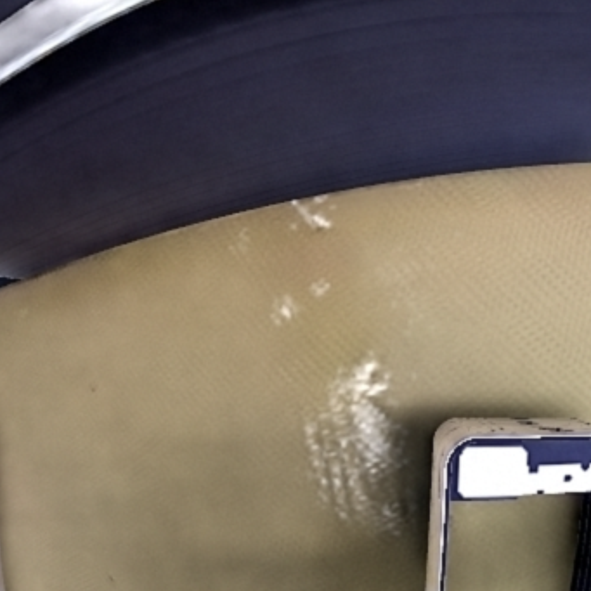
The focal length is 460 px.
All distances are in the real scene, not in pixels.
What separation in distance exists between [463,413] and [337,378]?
0.058 metres

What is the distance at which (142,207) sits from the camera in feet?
0.659

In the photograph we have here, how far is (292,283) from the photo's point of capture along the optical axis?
0.677 ft

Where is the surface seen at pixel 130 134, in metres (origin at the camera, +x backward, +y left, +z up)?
(-0.138, 0.055, 0.053)

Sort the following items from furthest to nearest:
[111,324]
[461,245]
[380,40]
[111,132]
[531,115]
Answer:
[111,324], [461,245], [531,115], [111,132], [380,40]

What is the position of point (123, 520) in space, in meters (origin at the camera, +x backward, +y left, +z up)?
(-0.207, 0.094, -0.111)

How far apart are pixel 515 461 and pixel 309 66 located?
5.21 inches

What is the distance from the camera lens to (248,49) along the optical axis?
0.110 metres

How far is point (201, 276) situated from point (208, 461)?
0.283 ft

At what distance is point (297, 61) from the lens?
0.391 feet

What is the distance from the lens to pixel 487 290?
0.620ft

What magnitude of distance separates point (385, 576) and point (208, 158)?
0.194 metres

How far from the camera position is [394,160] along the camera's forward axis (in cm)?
20.6

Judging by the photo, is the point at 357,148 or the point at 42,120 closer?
the point at 42,120

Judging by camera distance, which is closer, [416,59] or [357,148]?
[416,59]

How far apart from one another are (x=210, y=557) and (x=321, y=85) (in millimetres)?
206

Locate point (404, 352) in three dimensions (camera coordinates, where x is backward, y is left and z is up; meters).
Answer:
(-0.192, -0.047, -0.025)

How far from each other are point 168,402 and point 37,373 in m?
0.088

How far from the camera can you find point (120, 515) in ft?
0.680

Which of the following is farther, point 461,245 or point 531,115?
point 461,245

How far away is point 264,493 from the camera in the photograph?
19.5 centimetres

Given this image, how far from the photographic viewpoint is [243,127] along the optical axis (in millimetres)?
152

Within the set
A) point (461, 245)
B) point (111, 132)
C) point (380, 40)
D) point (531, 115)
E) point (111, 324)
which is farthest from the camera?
point (111, 324)
